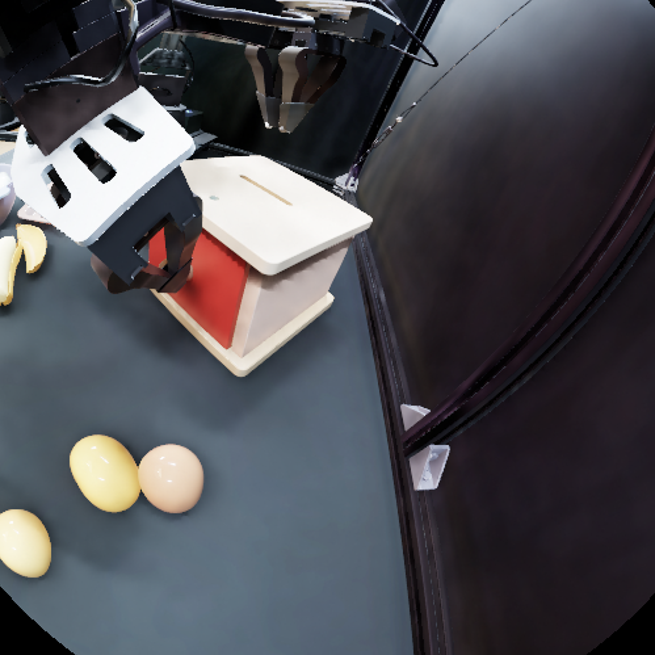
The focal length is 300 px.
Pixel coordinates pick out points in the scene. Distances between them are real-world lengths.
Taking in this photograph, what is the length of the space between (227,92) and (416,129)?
439 millimetres

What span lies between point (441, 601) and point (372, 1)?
0.464 m

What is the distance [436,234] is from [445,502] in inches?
9.71

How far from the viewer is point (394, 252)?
370 millimetres

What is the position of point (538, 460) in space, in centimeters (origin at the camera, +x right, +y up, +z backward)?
(11.5, -7.6, -12.7)

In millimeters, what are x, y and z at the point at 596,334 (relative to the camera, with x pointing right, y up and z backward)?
(138, -7, -111)

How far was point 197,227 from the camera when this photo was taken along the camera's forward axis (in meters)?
0.123

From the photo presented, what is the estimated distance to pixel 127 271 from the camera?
0.074 meters

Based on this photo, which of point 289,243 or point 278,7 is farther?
point 289,243

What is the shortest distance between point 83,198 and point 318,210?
0.189 m

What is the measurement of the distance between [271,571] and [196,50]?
0.861 m

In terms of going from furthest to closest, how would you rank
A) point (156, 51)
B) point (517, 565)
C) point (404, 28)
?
point (156, 51) > point (404, 28) > point (517, 565)

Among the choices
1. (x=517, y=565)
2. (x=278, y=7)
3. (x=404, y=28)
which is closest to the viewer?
(x=278, y=7)

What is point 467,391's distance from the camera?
172mm

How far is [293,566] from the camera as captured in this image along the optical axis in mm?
144

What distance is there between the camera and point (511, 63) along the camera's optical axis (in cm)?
17.6

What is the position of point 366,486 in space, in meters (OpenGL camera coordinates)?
(0.029, -0.118, -0.202)

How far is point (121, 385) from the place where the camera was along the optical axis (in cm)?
17.8

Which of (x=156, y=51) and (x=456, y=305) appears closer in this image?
(x=456, y=305)

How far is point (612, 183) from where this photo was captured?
101mm

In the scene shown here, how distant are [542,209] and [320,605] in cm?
29.1

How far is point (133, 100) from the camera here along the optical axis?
0.240 ft

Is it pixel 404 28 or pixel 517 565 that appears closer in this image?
pixel 517 565
